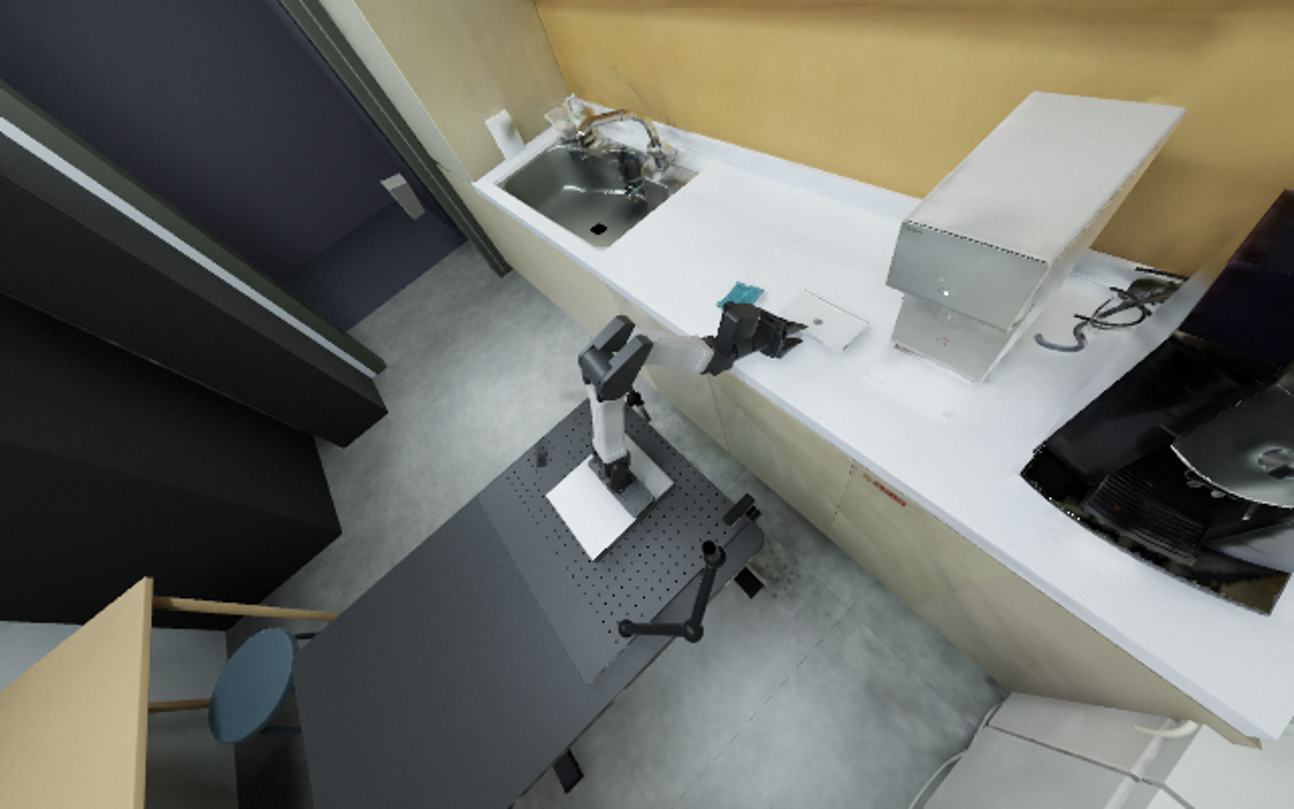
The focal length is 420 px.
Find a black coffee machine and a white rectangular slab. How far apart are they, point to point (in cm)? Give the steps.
Black coffee machine: at (1226, 379), depth ~ 43.6 cm
White rectangular slab: at (842, 326), depth ~ 93.8 cm
Difference across the image ~ 22.4 cm
Depth difference = 93.8 - 43.6 = 50.2 cm
Distance = sqrt(difference across the image**2 + depth difference**2) = sqrt(22.4**2 + 50.2**2) = 55.0 cm
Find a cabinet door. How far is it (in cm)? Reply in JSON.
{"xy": [700, 385], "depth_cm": 137.4}
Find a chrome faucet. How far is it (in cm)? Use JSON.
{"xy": [585, 126], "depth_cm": 131.8}
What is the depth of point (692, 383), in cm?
143.1
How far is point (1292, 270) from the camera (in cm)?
47.0
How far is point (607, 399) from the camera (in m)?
0.712
